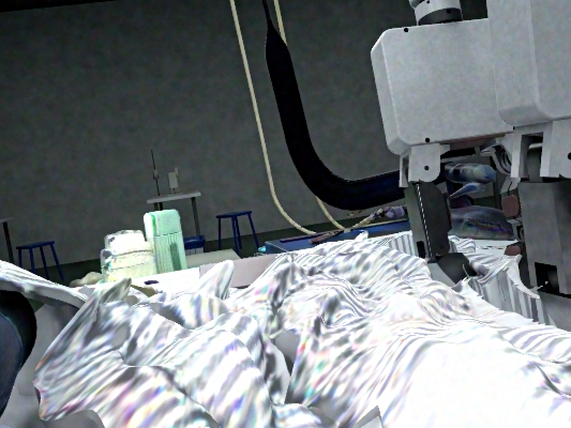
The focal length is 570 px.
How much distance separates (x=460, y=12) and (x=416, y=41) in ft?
0.202

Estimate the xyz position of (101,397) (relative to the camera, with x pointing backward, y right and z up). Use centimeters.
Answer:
(-29.3, -9.5, -9.5)

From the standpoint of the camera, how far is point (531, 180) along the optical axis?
15.63 inches

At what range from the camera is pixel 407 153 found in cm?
59.8

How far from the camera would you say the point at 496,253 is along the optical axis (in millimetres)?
833

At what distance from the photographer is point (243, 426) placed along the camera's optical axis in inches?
11.70

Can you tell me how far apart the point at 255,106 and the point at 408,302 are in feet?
3.853

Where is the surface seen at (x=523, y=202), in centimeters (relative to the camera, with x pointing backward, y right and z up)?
(-40.6, 16.6, 0.8)

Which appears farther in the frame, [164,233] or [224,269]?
[164,233]

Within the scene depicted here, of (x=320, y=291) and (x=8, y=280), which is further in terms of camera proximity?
(x=320, y=291)

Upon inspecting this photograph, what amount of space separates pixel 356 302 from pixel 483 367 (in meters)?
0.171

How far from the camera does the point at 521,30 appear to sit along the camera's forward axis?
37.0 cm

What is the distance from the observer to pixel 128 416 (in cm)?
27.7

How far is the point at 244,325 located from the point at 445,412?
0.146m

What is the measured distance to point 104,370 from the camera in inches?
12.59

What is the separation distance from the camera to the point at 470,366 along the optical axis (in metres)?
0.288

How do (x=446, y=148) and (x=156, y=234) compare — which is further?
(x=156, y=234)
